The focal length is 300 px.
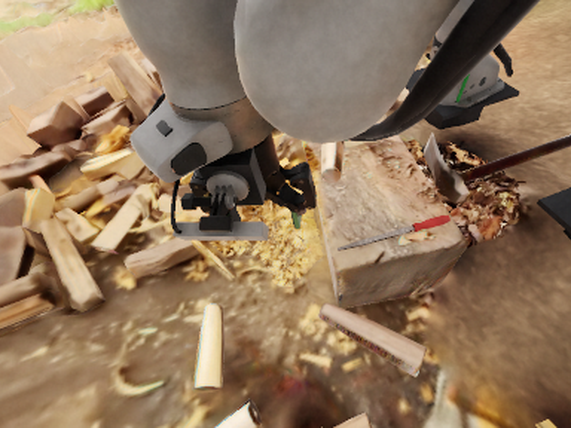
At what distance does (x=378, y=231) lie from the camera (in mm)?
508

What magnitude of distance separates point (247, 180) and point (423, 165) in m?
0.562

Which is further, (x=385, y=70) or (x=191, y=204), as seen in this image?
(x=191, y=204)

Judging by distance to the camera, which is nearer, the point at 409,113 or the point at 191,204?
the point at 409,113

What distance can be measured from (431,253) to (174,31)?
0.449 metres

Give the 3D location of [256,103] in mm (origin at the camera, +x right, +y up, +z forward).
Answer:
(-14, 57, 156)

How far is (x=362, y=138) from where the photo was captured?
0.992 feet

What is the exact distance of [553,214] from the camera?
0.514 metres

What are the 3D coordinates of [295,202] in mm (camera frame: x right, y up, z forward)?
(14, 14, 389)

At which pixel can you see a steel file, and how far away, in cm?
[433, 223], 47.9 cm

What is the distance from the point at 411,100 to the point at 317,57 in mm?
88

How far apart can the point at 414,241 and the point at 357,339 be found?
20.6cm

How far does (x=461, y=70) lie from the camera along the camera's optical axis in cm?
14.8

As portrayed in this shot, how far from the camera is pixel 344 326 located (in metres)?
0.545

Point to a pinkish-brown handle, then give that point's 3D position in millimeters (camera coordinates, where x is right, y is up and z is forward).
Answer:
(354, 329), at (127, -210, 534)

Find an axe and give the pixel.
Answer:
[446, 185]

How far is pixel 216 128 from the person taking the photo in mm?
252

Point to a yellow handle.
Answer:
(213, 372)

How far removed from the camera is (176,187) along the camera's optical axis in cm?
29.3

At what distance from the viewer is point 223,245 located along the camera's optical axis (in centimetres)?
72.9

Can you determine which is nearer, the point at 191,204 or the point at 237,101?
the point at 237,101
